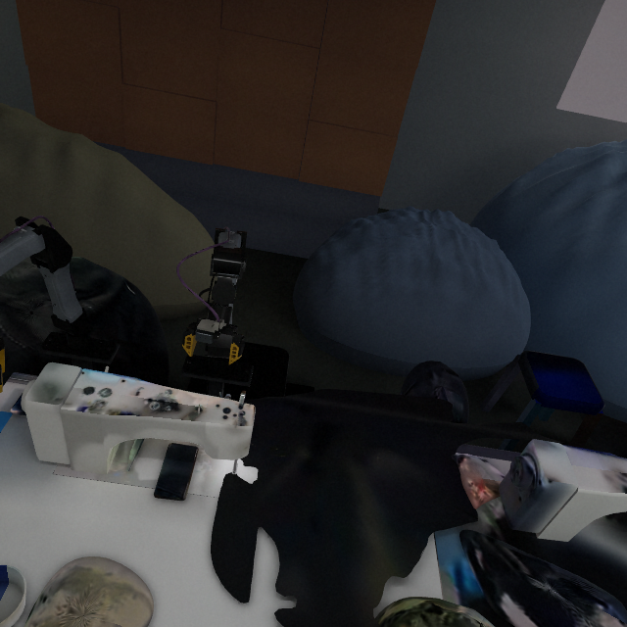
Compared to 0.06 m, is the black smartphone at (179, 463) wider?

yes

